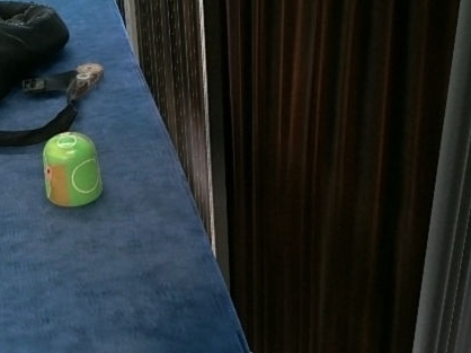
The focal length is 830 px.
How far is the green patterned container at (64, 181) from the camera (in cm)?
81.5
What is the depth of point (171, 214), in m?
0.79
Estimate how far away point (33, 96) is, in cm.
102.5
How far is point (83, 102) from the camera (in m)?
1.00
